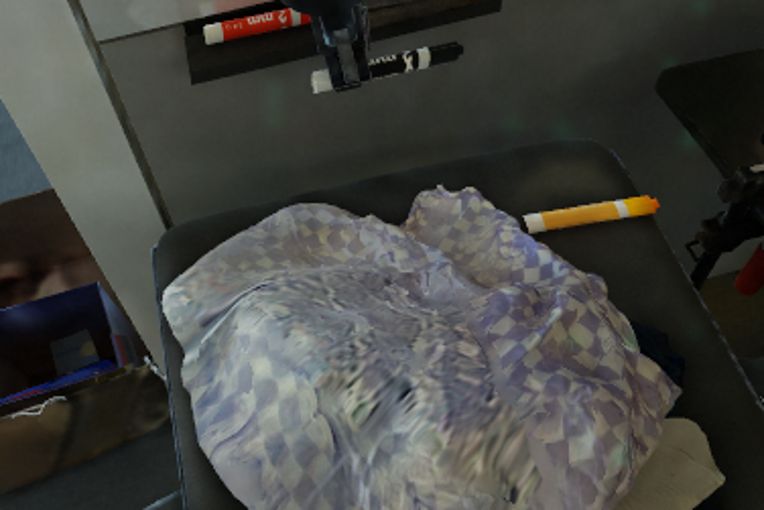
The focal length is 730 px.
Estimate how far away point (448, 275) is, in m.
0.61
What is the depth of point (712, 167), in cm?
116.7
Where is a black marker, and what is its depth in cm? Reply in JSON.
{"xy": [435, 55], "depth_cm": 58.5}
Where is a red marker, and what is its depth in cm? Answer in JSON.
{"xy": [222, 31], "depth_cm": 71.4}
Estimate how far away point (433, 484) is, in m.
0.47
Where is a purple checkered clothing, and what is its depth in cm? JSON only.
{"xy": [342, 317], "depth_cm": 56.2}
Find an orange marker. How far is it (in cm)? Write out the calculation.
Location: (545, 222)
Endpoints: (526, 224), (627, 208)
Span in pixels = sqrt((627 - 526)^2 + (224 - 208)^2) = 102 px
Physical span ≈ 9.6 cm
Distance from the camera = focal length * physical span / span in pixels = 730 * 9.6 / 102 = 68.7 cm
